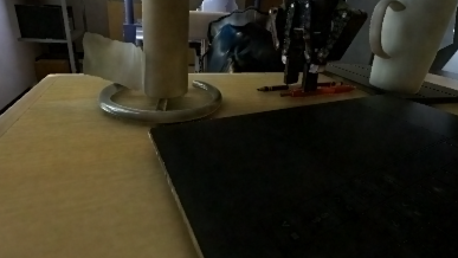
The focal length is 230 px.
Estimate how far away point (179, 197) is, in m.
0.12
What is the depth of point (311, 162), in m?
0.16
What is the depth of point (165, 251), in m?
0.10
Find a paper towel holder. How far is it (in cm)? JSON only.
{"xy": [105, 92], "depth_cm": 24.9}
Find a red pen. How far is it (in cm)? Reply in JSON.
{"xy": [339, 90], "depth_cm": 36.8}
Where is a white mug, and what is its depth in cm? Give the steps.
Position in the image: (404, 42)
Edges: (371, 19), (440, 47)
Size in pixels = sqrt((440 - 371)^2 + (47 - 19)^2) = 74 px
True size: about 11.2 cm
Distance = focal length * true size / size in pixels = 230 * 11.2 / 74 = 34.8 cm
